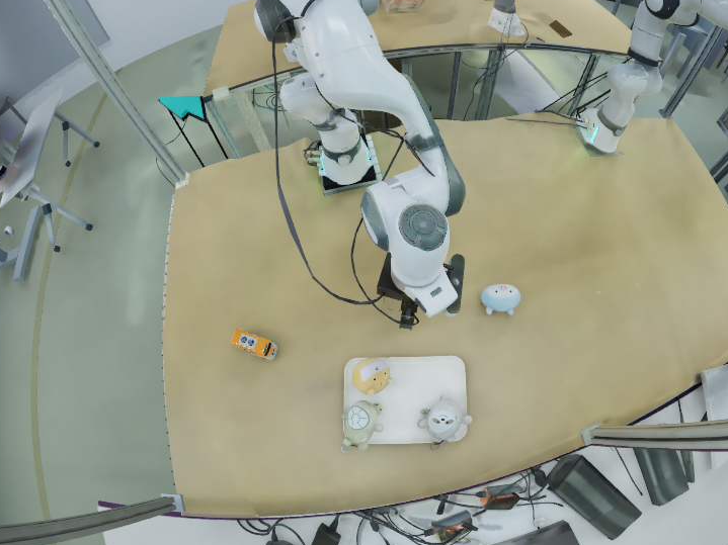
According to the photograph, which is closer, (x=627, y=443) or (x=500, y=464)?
(x=627, y=443)

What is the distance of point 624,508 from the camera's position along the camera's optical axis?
59.6 cm

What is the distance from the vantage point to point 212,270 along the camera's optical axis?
102.5cm

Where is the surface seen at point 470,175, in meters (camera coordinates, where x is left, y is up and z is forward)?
(-0.350, 0.322, 1.075)

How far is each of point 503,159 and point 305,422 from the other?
1.045m

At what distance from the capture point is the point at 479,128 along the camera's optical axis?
1157 millimetres

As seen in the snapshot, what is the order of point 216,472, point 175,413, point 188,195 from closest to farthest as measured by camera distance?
point 216,472, point 175,413, point 188,195

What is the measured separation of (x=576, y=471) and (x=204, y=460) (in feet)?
3.305

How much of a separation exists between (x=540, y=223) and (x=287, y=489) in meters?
1.067

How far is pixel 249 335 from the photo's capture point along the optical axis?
0.876 m

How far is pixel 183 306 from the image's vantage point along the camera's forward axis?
98.6cm

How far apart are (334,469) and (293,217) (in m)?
0.748

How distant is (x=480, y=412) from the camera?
2.610ft

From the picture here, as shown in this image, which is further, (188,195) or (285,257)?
(188,195)

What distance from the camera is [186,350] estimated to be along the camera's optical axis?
929 millimetres

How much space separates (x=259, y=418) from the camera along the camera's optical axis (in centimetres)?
83.9

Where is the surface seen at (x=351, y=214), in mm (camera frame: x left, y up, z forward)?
(38, 177, 1053)
